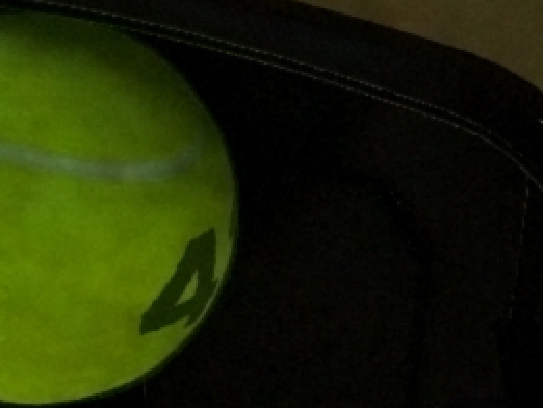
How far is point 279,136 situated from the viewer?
18.7 cm

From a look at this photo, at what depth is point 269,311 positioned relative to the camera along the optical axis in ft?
0.67

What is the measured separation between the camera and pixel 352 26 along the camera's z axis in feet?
0.41

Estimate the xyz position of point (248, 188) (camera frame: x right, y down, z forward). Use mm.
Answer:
(-4, -3, 193)

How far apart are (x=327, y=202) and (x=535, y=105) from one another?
0.07 metres

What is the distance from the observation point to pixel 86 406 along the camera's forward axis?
25.4 cm

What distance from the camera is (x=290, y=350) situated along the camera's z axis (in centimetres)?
20.8

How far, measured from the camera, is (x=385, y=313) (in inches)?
7.55

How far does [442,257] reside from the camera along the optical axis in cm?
18.3

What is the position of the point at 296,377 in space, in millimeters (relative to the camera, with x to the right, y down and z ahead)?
(5, 37, 211)

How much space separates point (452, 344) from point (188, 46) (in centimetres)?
7.6

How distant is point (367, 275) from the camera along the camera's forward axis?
0.19m

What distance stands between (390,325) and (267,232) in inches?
1.19

